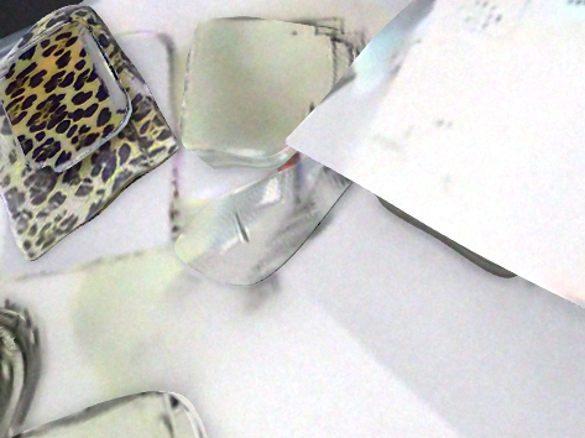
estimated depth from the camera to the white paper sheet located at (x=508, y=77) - 318mm.
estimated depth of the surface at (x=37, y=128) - 576mm.
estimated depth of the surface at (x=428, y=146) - 329mm.
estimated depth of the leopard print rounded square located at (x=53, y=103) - 580mm.
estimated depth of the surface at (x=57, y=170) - 552mm.
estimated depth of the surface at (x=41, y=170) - 589mm.
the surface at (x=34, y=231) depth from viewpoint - 569mm.
